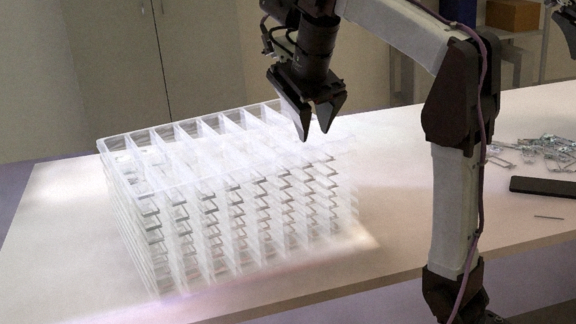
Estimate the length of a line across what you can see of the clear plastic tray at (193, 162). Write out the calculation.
Real size ≈ 43.3 cm
Edges: (113, 176), (337, 126)
Size in pixels = √((337 - 113)² + (176 - 126)²) = 230 px
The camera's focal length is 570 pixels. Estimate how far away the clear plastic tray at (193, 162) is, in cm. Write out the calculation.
Distance = focal length × real size / size in pixels = 570 × 43.3 / 230 = 107.3 cm
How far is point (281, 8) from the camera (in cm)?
82.1
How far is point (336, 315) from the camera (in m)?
2.075
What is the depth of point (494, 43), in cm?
68.6
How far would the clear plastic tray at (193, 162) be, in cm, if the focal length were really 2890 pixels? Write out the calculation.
Distance = focal length × real size / size in pixels = 2890 × 43.3 / 230 = 544.1 cm
